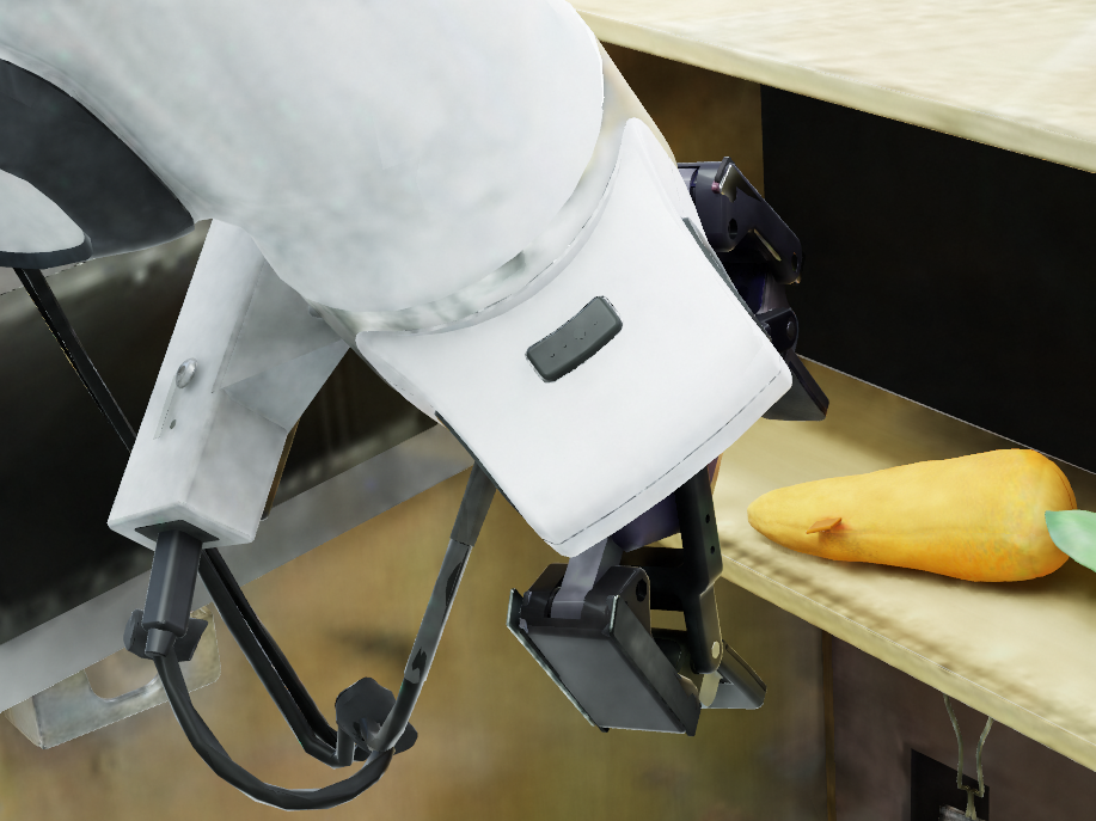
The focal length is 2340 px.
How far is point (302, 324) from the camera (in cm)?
57.0
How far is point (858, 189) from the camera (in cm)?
87.8
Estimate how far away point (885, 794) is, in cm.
102.5
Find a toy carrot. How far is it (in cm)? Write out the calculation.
Pixel: (936, 519)
Opposite edges: (918, 462), (924, 569)
Span in the image = √((924 − 918)² + (569 − 462)²) = 107 px
Real span ≈ 3.5 cm
Depth = focal length × real span ÷ span in the image = 2340 × 3.5 ÷ 107 = 76.5 cm
